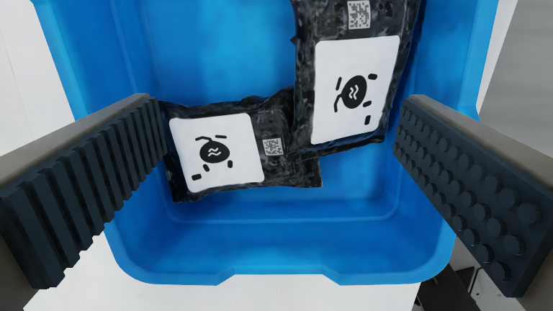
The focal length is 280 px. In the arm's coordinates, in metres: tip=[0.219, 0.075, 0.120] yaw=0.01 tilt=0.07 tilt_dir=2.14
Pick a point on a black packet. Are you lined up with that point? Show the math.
Black packet: pixel (328, 81)
Spot straight below the gripper: (286, 70)
Gap right in the picture ≈ 0.027 m
Gap up in the picture ≈ 0.000 m
Picture right, in the arm's axes = (cos(yaw), sin(yaw)) = (cos(0.01), sin(0.01)) = (1.000, 0.010)
Picture up, in the arm's axes = (-sin(yaw), cos(yaw)) = (-0.010, 1.000)
Move = gap right · picture right + gap up · picture up = 0.027 · (1.000, 0.010) + 0.000 · (-0.010, 1.000) = (0.027, 0.000) m
New position = tip + move = (0.219, 0.075) + (0.027, 0.000) = (0.246, 0.075) m
Length of the move = √(0.027² + 0.000²) = 0.027 m
Lined up (within 0.02 m)? 0.027 ≥ 0.02, so no
